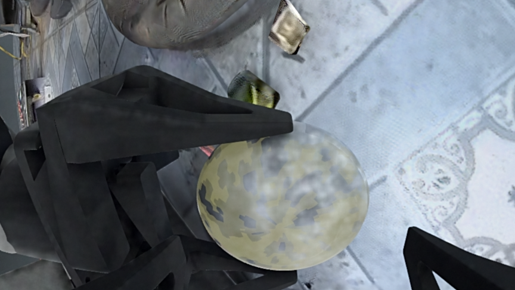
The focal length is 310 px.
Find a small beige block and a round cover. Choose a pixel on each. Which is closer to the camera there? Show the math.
Small beige block: pixel (288, 21), depth ≈ 25.8 cm
Round cover: pixel (319, 207), depth ≈ 11.7 cm
Depths: 11.7 < 25.8
Closer: round cover
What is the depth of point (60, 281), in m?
0.35
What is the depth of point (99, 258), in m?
0.09
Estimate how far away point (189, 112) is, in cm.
9.8
